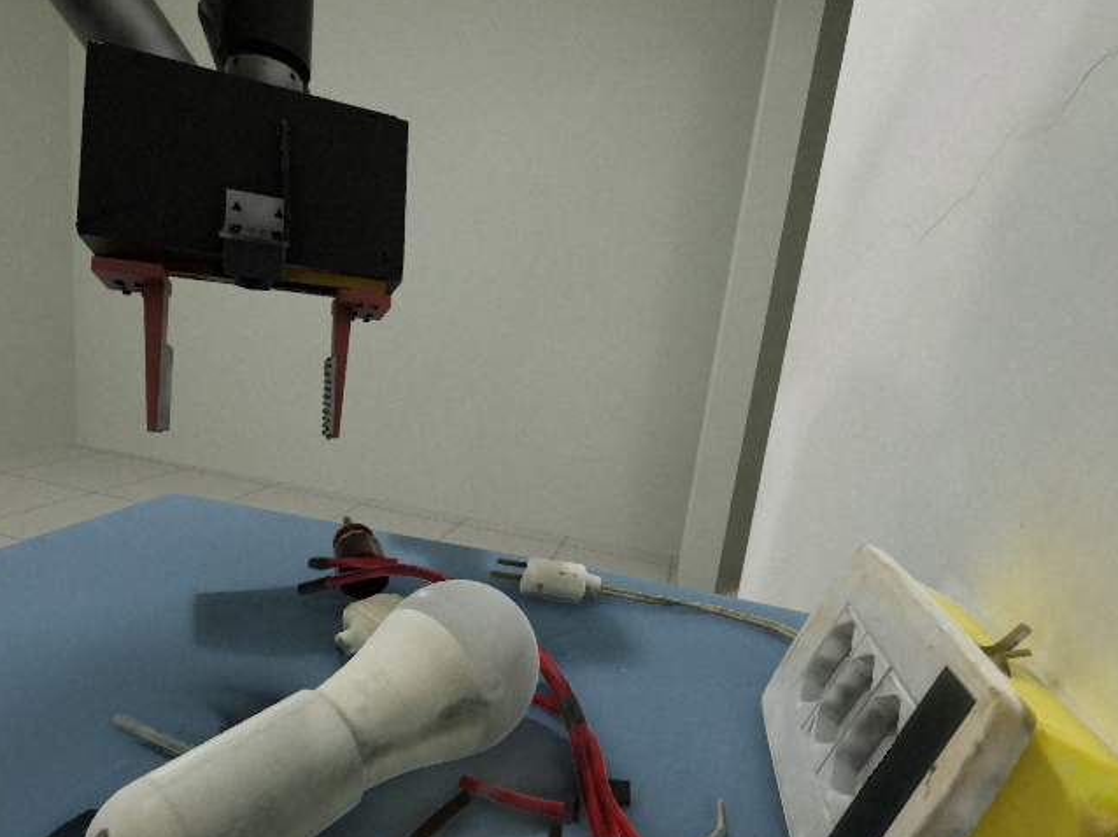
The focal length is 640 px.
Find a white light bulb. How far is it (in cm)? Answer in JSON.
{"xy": [449, 704], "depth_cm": 19.2}
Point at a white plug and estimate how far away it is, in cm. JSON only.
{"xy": [535, 582], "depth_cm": 34.7}
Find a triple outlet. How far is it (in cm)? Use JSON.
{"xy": [950, 750], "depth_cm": 15.5}
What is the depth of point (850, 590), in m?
0.245
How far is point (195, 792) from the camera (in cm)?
14.8
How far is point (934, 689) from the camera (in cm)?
17.1
